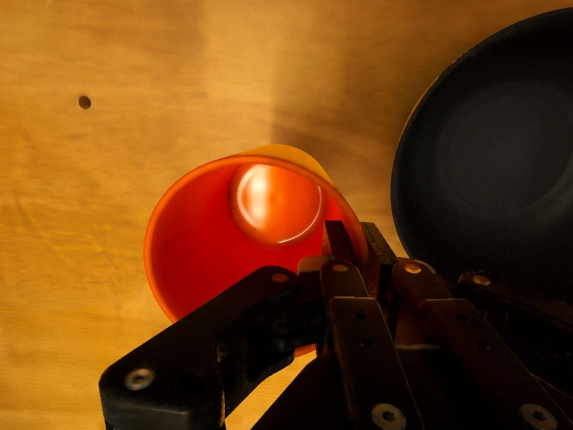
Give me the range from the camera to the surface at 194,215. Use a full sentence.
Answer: The estimated depth of the surface at 194,215 from the camera is 0.180m.
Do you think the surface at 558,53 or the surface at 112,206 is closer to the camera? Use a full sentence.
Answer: Looking at the surface at 558,53 and the surface at 112,206, what sits nearer the lens is the surface at 558,53.
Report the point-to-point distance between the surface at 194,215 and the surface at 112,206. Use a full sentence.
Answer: The segment joining the surface at 194,215 and the surface at 112,206 has a length of 0.177m.
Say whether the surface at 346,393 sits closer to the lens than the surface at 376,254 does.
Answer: yes
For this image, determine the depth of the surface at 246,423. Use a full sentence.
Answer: Relative to the camera, the surface at 246,423 sits at a depth of 0.403m.
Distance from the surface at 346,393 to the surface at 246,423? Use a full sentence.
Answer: The segment joining the surface at 246,423 and the surface at 346,393 has a length of 0.371m.
